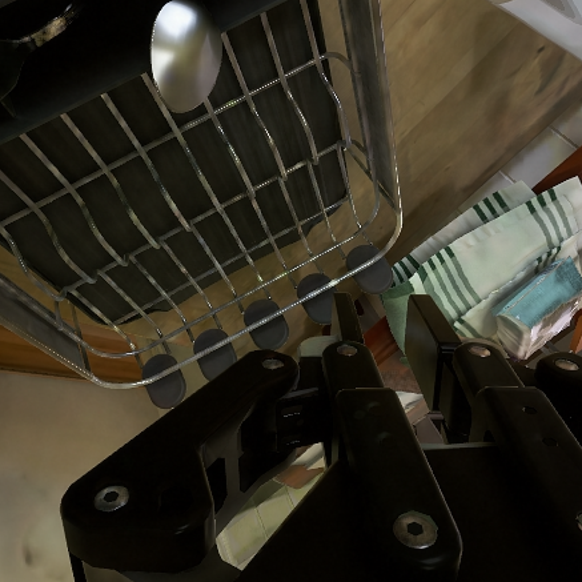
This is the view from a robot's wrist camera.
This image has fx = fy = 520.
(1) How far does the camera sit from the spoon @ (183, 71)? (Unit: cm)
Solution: 23.1
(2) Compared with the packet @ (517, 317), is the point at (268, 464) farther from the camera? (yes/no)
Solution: No.
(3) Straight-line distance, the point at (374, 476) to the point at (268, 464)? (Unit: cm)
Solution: 4.6
